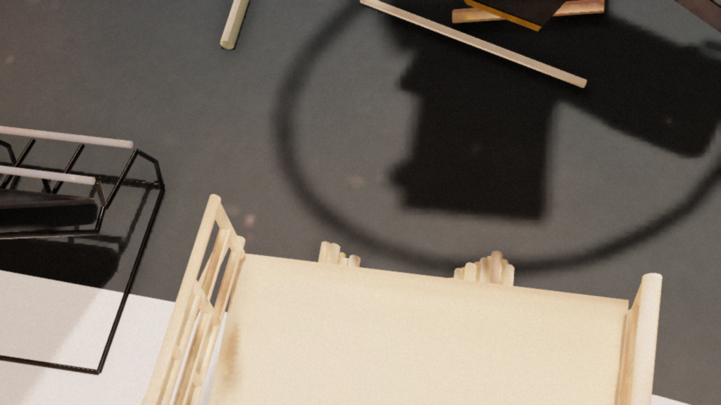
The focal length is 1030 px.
From the camera's point of view, which is nearer: the black phone @ (16, 216) or the loose wooden stick @ (233, 19)?
[A] the black phone [B] the loose wooden stick
[A]
From the camera's point of view, which is nearer: the miniature wooden daybed @ (599, 344) or the thin wooden stick @ (514, 57)?
[A] the miniature wooden daybed [B] the thin wooden stick
[A]
From the camera's point of view, which is nearer: the black wire stand @ (46, 176) or pixel (465, 336)?
[A] the black wire stand @ (46, 176) [B] pixel (465, 336)
[B]
From the camera's point of view, which is nearer: pixel (305, 302) or pixel (124, 183)?
[A] pixel (305, 302) [B] pixel (124, 183)
[A]
From the camera's point of view, which is nearer: pixel (11, 343) or pixel (579, 361)?
[A] pixel (11, 343) [B] pixel (579, 361)
[B]
